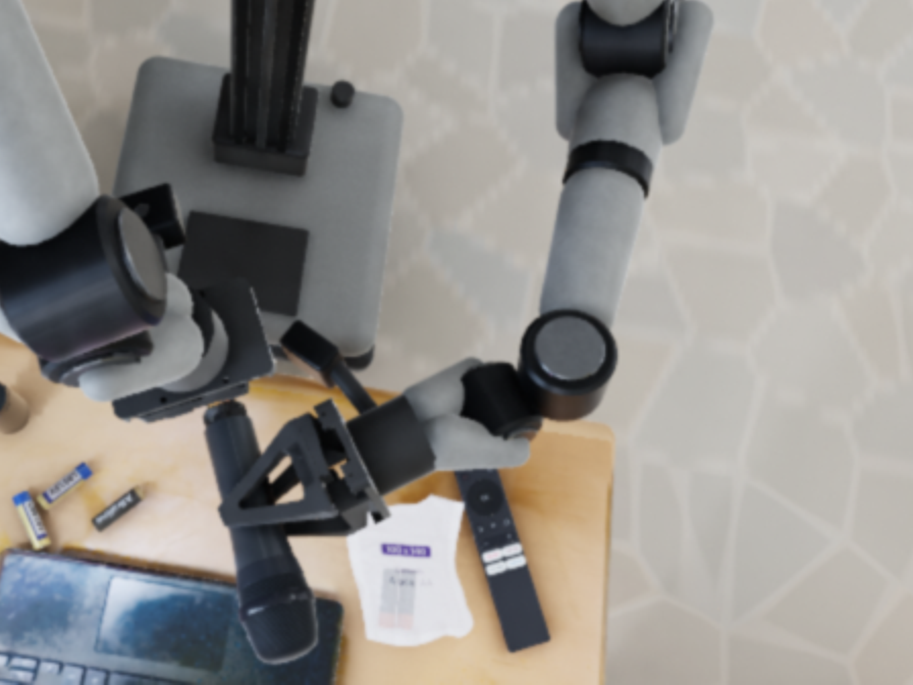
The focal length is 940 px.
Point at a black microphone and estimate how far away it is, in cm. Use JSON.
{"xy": [284, 637], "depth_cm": 58.8}
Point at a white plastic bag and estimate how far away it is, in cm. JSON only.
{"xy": [394, 588], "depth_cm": 82.4}
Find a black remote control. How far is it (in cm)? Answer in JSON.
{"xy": [510, 559], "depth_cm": 84.6}
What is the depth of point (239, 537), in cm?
62.3
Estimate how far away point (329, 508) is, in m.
0.595
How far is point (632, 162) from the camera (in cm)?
68.7
